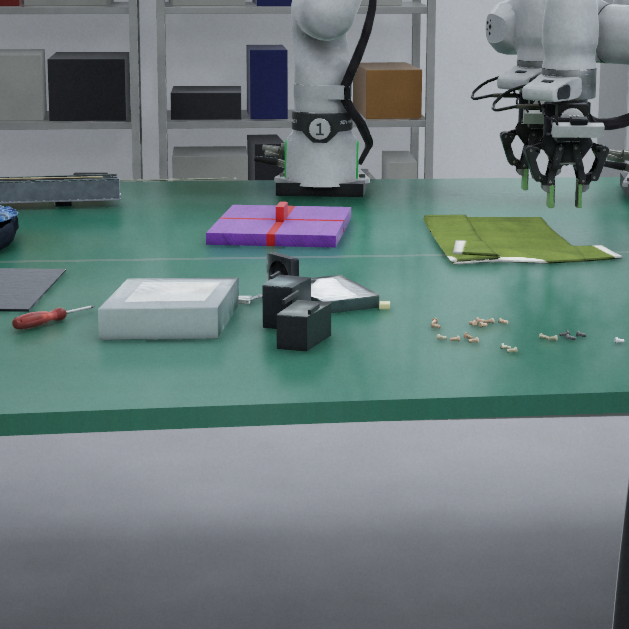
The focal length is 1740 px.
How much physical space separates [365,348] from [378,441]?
2.178 m

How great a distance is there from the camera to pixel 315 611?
129.08 inches

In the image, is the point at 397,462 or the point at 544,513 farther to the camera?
the point at 397,462

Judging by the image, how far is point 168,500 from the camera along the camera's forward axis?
390.2 cm

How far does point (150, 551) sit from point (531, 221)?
1105 mm

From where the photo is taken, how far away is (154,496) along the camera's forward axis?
12.889 ft

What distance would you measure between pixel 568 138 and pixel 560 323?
0.561 m

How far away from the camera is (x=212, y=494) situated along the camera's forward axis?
3943 mm

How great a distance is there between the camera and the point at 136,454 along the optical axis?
4.235 meters

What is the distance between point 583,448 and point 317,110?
136.5 centimetres

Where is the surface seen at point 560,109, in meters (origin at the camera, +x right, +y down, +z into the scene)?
(0.393, -0.328, 2.780)

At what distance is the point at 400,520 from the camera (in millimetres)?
3774

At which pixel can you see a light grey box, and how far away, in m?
(195, 307), 2.220 m

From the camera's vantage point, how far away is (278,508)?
385.0 cm

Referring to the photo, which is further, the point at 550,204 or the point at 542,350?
the point at 550,204

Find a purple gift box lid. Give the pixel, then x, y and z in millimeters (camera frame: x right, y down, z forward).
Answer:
[310,226], at (-7, -148, 2924)

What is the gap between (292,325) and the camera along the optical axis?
2164 mm

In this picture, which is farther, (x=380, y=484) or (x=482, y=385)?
(x=380, y=484)

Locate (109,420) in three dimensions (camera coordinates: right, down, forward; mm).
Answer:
(-226, 117, 1914)
